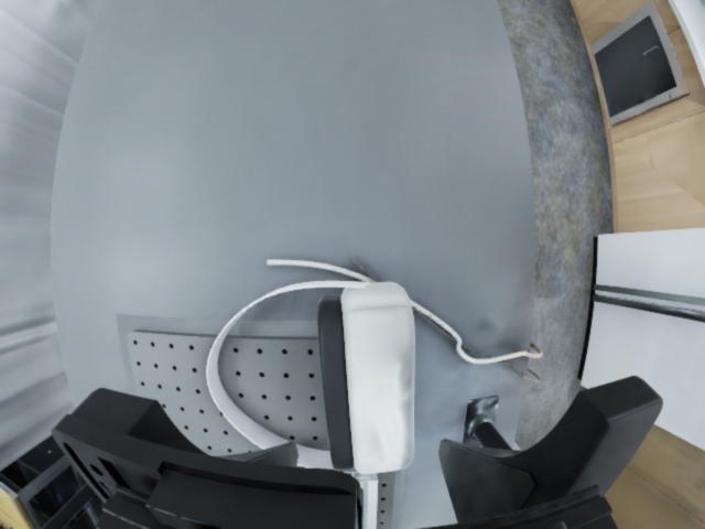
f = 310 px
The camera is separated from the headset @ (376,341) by 22 centimetres.
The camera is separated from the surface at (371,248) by 31 centimetres.
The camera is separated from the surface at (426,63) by 30 centimetres.
